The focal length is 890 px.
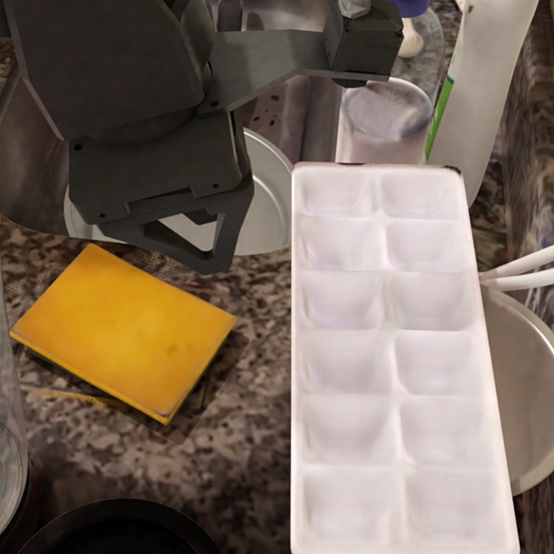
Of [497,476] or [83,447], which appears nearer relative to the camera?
[497,476]

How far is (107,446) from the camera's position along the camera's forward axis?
53.0 centimetres

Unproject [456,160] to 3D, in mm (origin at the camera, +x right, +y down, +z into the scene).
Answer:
(119, -78, 593)

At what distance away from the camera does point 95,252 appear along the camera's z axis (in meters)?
0.59

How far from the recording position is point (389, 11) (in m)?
0.35

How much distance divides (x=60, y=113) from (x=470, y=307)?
0.748 ft

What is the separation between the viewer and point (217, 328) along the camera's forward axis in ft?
1.83

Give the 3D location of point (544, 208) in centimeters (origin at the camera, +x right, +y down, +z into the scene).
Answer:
(16.5, -4.2, 54.9)

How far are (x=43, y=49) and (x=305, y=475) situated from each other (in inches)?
8.14

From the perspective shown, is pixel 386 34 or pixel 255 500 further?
pixel 255 500

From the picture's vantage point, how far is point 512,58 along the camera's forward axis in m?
0.54

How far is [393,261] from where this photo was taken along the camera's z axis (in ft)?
1.55

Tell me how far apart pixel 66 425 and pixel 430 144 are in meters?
0.30

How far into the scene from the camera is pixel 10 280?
59.8 cm

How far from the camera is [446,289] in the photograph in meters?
0.46

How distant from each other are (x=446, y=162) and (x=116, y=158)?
31.1 centimetres

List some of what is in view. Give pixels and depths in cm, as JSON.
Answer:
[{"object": "white bottle", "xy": [468, 131], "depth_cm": 57.4}, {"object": "white ice cube tray", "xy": [383, 379], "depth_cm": 42.2}, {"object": "yellow sponge", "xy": [159, 362], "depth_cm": 54.1}]

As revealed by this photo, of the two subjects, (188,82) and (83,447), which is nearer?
(188,82)
